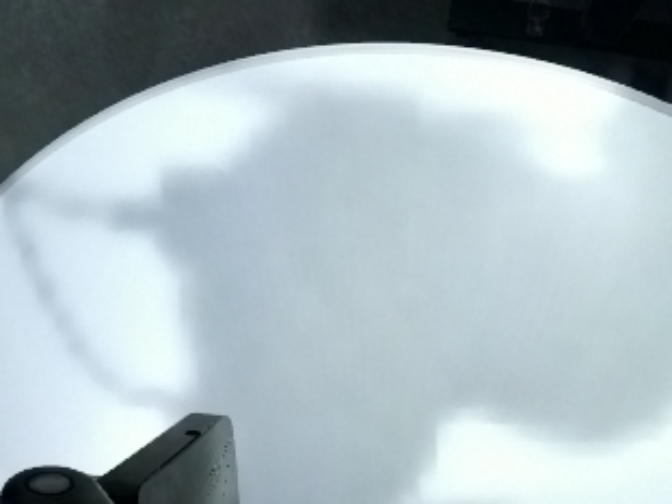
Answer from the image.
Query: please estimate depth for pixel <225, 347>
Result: 49.9 centimeters, roughly.
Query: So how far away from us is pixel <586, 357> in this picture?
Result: Somewhere near 44.9 centimeters.
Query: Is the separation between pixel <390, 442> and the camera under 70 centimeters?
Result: yep
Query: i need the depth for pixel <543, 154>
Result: I'd say 45.0 centimeters.
